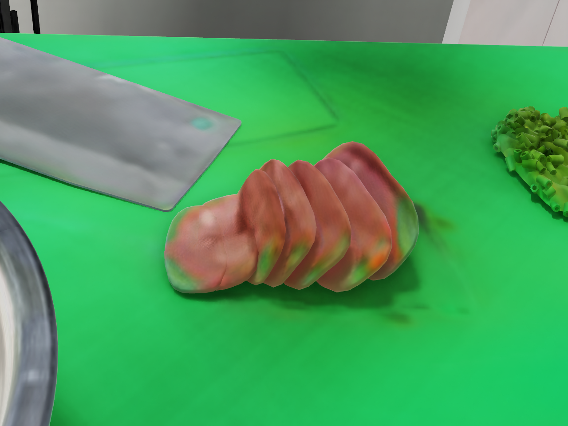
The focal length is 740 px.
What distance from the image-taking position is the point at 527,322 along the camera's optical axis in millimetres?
298

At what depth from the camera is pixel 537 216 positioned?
35.3 centimetres

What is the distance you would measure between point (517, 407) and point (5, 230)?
183mm

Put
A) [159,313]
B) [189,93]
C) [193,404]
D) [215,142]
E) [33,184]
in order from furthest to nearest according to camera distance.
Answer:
[189,93]
[215,142]
[33,184]
[159,313]
[193,404]

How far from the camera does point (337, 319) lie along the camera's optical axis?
28.7 cm

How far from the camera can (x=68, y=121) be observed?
36.2 cm

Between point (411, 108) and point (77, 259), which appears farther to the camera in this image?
point (411, 108)

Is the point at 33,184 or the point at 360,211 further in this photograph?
the point at 33,184

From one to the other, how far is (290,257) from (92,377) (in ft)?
0.275

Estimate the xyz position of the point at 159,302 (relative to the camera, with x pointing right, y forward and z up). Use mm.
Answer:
(-48, 283, -34)

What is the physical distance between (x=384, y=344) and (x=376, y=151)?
12.9 cm

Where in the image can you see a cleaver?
(134,155)

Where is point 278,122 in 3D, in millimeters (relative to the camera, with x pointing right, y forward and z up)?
(-3, 391, 48)

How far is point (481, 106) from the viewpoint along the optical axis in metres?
0.429

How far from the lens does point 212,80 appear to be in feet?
1.366

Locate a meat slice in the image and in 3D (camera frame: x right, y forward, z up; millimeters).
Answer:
(201, 266), at (-32, 290, -21)

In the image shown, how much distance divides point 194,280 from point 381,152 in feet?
0.456

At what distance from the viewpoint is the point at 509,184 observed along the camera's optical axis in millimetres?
371

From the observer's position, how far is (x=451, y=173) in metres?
0.373
